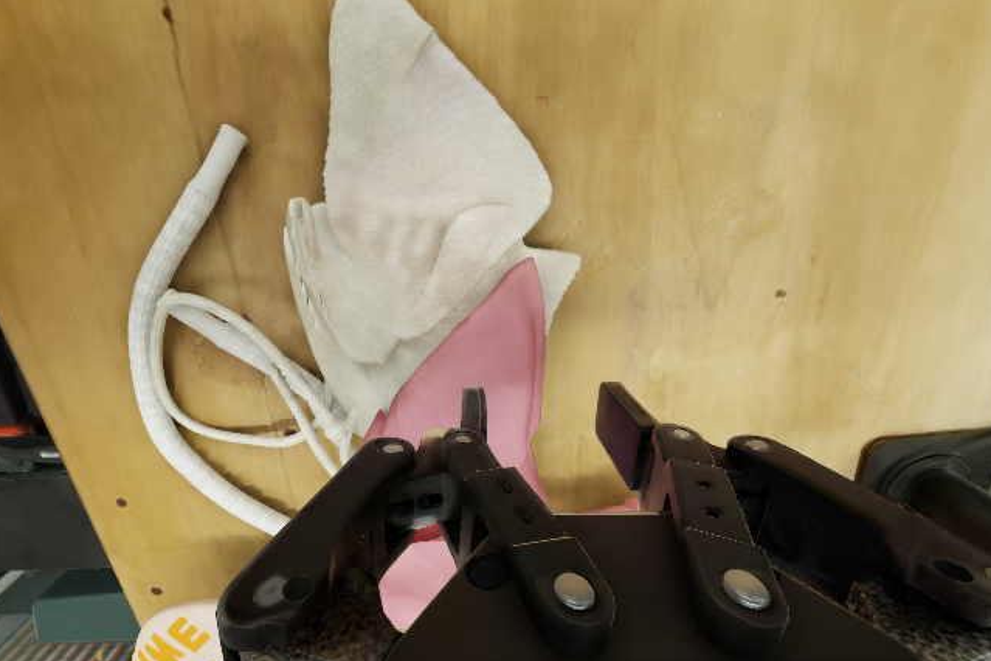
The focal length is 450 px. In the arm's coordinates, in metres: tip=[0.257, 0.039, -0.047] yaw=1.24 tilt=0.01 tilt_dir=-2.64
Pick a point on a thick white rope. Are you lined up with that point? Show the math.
Thick white rope: pixel (151, 286)
Spot straight below the gripper: (526, 375)
Error right in the image ≈ -0.195 m
Error up in the image ≈ 0.017 m
Image right, in the arm's axes = (cos(yaw), sin(yaw)) = (cos(1.24), sin(1.24)) = (0.325, 0.946)
Image up, in the arm's axes = (-sin(yaw), cos(yaw)) = (-0.946, 0.325)
Move = error right × image right + error up × image up = -0.195 × (0.325, 0.946) + 0.017 × (-0.946, 0.325) = (-0.079, -0.179) m
Goal = tip + move = (0.257, 0.039) + (-0.079, -0.179) = (0.178, -0.140) m
Distance to move = √((-0.079)² + (-0.179)²) = 0.196 m
Lined up (within 0.02 m)? 0.196 ≥ 0.02, so no
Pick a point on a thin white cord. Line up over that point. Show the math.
Thin white cord: pixel (343, 439)
Spot straight below the gripper: (526, 375)
Error right in the image ≈ -0.090 m
Error up in the image ≈ -0.053 m
Image right, in the arm's axes = (cos(yaw), sin(yaw)) = (cos(1.24), sin(1.24)) = (0.325, 0.946)
Image up, in the arm's axes = (-sin(yaw), cos(yaw)) = (-0.946, 0.325)
Move = error right × image right + error up × image up = -0.090 × (0.325, 0.946) + (-0.053) × (-0.946, 0.325) = (0.021, -0.102) m
Goal = tip + move = (0.257, 0.039) + (0.021, -0.102) = (0.278, -0.063) m
Distance to move = √(0.021² + (-0.102)²) = 0.104 m
Already lined up (within 0.02 m)? 0.104 ≥ 0.02, so no
